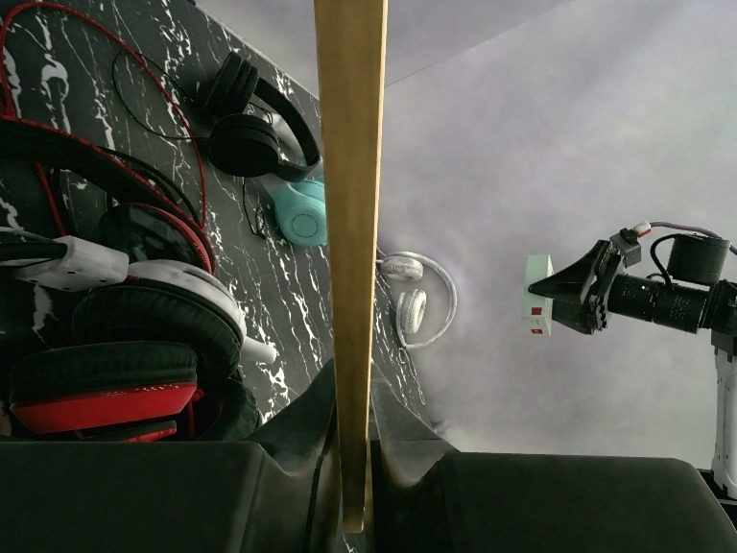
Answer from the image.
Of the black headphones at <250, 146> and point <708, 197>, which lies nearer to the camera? the black headphones at <250, 146>
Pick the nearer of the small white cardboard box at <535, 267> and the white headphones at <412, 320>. the small white cardboard box
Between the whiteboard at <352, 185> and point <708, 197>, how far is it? approximately 36.2 inches
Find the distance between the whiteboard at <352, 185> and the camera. approximately 1.7 inches
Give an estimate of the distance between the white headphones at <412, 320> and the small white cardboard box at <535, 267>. approximately 10.7 inches
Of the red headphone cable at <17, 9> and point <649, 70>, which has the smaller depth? the red headphone cable at <17, 9>
